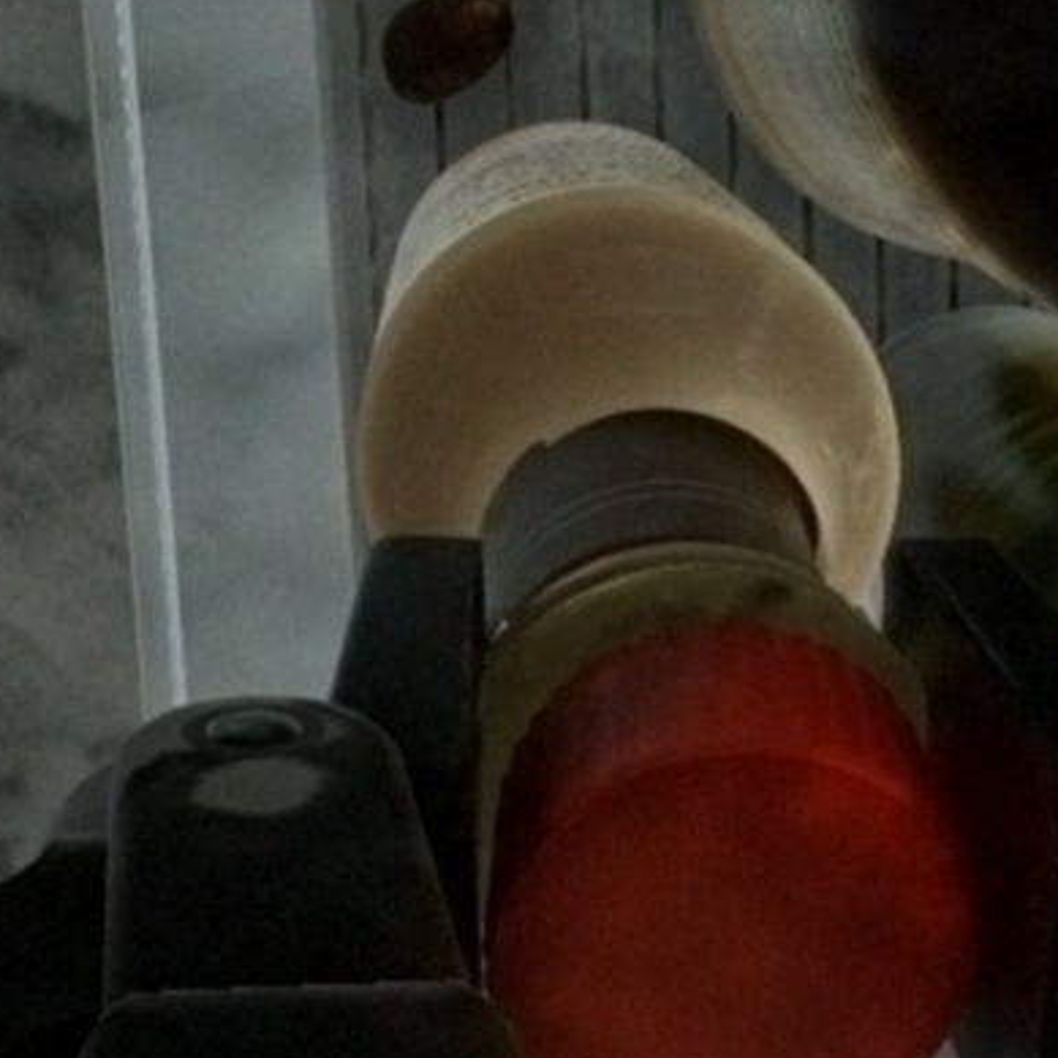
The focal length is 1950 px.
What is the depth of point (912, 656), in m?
0.111
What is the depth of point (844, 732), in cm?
9.3
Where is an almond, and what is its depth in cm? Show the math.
Location: (461, 23)
Endpoints: (383, 65), (513, 21)
Apparent size = √((513 − 383)² + (65 − 21)²) = 137 px
Physical size ≈ 1.8 cm
Depth = focal length × physical size / apparent size = 1950 × 1.8 / 137 = 25.6 cm
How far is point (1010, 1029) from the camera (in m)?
0.091
